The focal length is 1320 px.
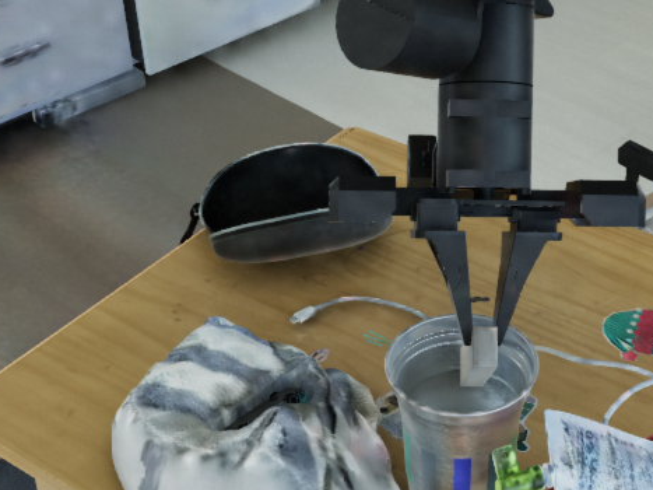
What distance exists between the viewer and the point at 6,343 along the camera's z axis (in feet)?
8.321

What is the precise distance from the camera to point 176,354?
3.112 feet

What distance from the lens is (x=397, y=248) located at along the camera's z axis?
1.137m

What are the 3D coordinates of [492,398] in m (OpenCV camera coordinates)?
(0.112, 0.103, 0.882)

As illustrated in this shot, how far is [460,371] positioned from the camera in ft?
2.790

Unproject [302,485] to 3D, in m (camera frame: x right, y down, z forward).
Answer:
(-0.015, 0.151, 0.829)

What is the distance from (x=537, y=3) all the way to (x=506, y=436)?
0.879 ft

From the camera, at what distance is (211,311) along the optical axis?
1.079 m

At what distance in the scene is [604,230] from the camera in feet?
3.754

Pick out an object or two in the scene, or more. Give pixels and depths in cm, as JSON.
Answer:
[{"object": "rectangular block", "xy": [484, 346], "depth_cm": 78.2}, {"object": "black glasses case", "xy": [281, 220], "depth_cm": 107.4}, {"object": "pouch", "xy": [607, 461], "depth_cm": 78.6}]

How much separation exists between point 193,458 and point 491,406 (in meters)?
0.202

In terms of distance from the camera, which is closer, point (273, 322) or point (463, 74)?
point (463, 74)

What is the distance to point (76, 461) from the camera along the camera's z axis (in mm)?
947

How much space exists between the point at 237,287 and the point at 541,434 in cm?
29.7

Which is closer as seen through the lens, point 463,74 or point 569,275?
point 463,74

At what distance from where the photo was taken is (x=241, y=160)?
1.141m
